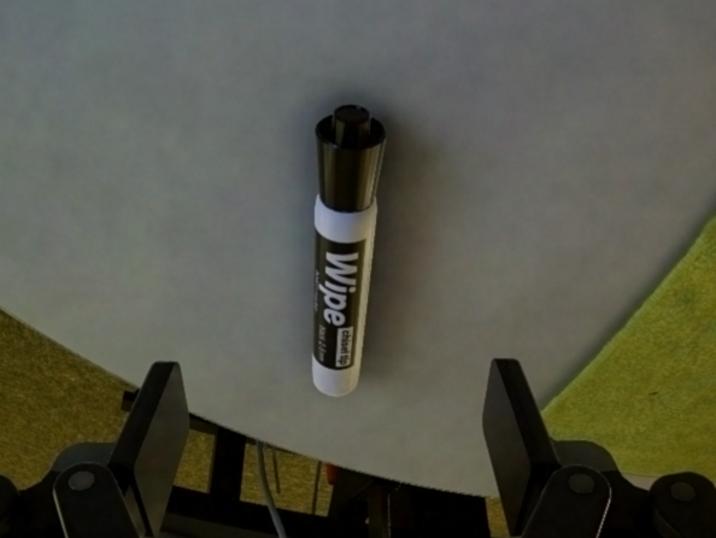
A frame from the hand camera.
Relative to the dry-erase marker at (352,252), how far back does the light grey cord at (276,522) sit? 15.5 centimetres
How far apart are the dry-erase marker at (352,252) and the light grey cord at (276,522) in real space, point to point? 22.6 centimetres
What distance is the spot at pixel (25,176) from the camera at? 17.7 centimetres
